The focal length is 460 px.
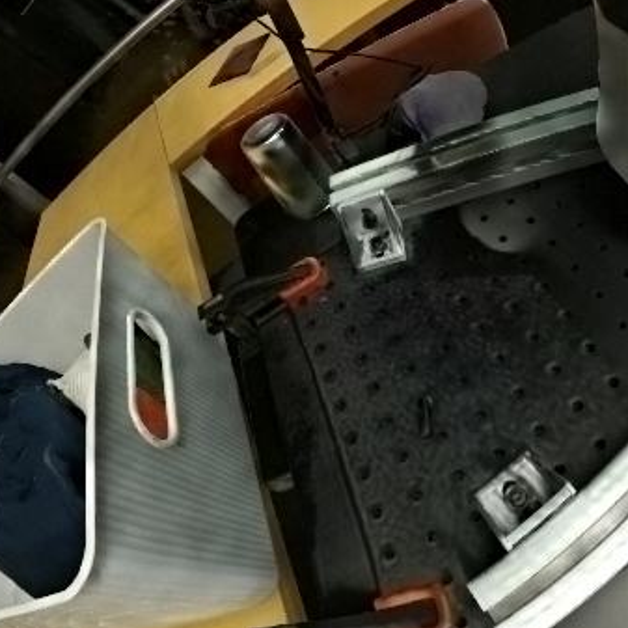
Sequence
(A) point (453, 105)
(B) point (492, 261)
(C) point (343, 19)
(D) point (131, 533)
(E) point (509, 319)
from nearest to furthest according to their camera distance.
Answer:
(D) point (131, 533), (E) point (509, 319), (B) point (492, 261), (A) point (453, 105), (C) point (343, 19)

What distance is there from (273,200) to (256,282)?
0.161 m

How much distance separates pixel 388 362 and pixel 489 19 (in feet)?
1.892

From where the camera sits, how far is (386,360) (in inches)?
11.67

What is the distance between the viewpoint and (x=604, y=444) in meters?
0.201

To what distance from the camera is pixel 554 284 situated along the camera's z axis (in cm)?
26.3

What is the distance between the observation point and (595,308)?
9.47 inches

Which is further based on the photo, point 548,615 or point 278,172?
point 278,172

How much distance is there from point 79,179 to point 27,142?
0.670 ft

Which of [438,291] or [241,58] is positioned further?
[241,58]

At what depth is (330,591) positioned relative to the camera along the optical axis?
238mm

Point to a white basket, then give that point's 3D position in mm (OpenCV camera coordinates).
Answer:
(155,532), at (-74, 106, 194)

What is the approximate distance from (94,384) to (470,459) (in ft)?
0.671

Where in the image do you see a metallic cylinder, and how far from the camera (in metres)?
(274,157), 0.382 metres

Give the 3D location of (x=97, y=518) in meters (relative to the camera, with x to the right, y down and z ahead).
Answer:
(-0.090, 0.089, 0.166)

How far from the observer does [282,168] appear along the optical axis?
15.39 inches

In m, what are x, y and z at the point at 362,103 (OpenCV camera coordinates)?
(0.082, -0.319, 0.646)

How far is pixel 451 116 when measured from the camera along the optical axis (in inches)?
13.99

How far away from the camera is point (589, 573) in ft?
0.469
